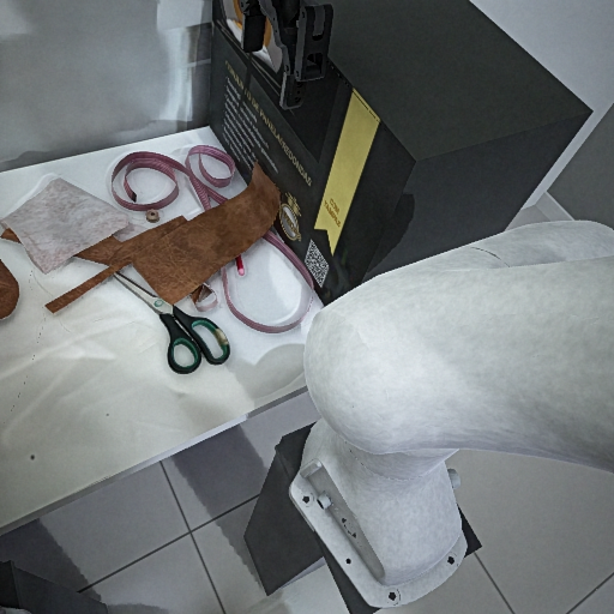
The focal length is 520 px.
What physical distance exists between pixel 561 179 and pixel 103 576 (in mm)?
1939

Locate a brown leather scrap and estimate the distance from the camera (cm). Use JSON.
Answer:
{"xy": [247, 214], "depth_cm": 79.6}

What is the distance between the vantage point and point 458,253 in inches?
13.06

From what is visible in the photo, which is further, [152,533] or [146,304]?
[152,533]

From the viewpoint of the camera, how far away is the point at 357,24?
1.941 feet

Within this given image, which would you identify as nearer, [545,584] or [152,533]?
[152,533]

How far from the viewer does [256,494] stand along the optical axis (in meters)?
1.30

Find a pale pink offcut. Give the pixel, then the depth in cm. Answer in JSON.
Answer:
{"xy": [55, 221], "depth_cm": 74.5}

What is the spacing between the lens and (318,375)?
0.30m

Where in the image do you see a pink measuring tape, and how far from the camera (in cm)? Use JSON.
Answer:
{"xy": [138, 156], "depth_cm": 84.0}

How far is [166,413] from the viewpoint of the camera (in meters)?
0.63

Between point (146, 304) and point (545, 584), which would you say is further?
point (545, 584)

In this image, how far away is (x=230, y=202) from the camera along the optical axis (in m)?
0.80

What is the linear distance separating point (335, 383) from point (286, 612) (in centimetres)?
109.9

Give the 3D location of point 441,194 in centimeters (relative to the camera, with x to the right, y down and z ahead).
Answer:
(14.4, -12.0, 55.7)

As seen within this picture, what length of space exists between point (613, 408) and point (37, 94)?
2.594 ft

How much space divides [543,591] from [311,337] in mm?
1332

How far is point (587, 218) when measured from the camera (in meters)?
1.92

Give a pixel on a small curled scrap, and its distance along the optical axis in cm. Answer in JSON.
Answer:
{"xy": [206, 290], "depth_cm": 73.1}

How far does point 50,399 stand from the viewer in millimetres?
615

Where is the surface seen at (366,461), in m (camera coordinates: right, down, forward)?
(0.054, 0.141, 0.477)
